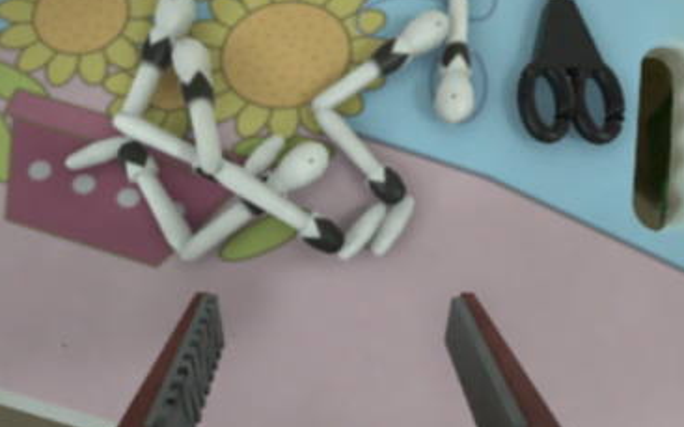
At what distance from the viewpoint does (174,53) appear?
174mm

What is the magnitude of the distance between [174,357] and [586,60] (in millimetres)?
221

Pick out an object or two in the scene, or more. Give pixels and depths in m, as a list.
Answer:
- black handled scissors (554, 51): 0.189 m

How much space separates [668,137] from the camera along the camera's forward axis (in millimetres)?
368

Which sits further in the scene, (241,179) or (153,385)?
(241,179)

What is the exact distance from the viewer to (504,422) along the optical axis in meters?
0.082

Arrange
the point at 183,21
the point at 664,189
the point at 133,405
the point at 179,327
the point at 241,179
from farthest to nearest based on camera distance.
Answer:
the point at 664,189 → the point at 183,21 → the point at 241,179 → the point at 179,327 → the point at 133,405

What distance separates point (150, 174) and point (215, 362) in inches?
4.06

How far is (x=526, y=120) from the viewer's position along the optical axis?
0.184 m

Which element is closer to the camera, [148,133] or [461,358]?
[461,358]

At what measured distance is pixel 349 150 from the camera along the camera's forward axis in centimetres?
17.6

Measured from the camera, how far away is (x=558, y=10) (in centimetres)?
19.3

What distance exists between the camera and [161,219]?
166 mm

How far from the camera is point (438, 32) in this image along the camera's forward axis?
18.1 centimetres

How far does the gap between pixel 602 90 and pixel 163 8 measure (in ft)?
0.735

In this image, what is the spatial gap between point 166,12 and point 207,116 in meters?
0.066

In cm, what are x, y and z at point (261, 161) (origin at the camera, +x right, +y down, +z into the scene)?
(-3.9, -2.5, 17.4)

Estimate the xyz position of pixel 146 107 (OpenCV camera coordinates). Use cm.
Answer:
(-10.0, -5.4, 18.1)
